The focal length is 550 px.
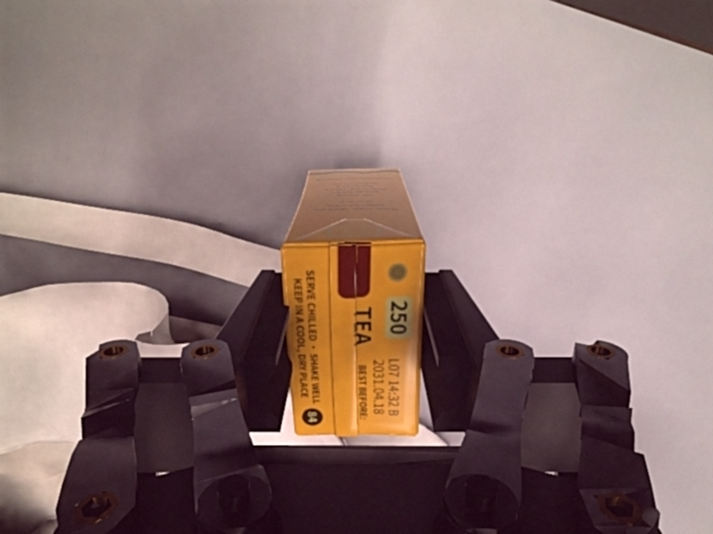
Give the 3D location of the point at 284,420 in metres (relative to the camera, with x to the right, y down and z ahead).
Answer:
(-0.033, 0.071, 0.255)

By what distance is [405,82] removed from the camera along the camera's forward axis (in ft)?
0.836

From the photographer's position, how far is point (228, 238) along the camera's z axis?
274 millimetres

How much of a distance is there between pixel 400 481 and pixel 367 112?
20.2 centimetres

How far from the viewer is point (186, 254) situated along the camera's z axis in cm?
27.3

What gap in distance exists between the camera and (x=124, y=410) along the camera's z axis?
101 mm

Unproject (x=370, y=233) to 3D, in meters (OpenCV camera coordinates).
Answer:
(0.004, -0.010, 0.154)

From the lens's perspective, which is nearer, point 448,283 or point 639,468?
point 639,468

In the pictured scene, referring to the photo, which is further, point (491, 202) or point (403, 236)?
point (491, 202)

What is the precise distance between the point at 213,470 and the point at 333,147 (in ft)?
0.660

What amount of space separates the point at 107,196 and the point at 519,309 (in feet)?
0.725

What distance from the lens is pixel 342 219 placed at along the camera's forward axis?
169mm

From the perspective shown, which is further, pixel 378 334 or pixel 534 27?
pixel 534 27

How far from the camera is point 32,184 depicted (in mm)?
273

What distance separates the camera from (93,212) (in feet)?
0.894

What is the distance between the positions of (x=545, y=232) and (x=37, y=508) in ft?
1.121

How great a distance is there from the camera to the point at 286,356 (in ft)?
0.523
